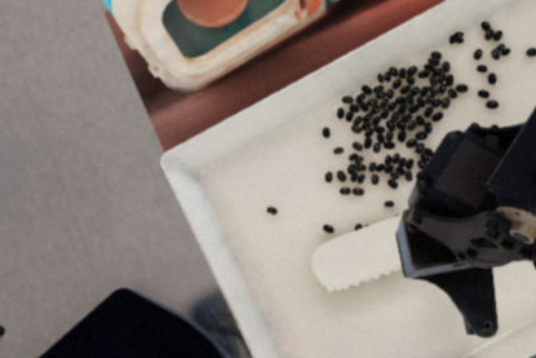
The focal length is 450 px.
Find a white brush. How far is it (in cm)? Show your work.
Position in the image: (355, 261)
Endpoints: (353, 231), (369, 278)
Span in pixels = sqrt((369 - 353)**2 + (278 - 231)**2) = 50 px
Physical span ~ 3.6 cm
Depth = focal length * physical span / span in pixels = 450 * 3.6 / 50 = 32.4 cm
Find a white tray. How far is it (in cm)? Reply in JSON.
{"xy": [346, 341], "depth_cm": 33.3}
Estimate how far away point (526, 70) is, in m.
0.357
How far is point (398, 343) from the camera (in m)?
0.329
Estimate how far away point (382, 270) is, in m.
0.313
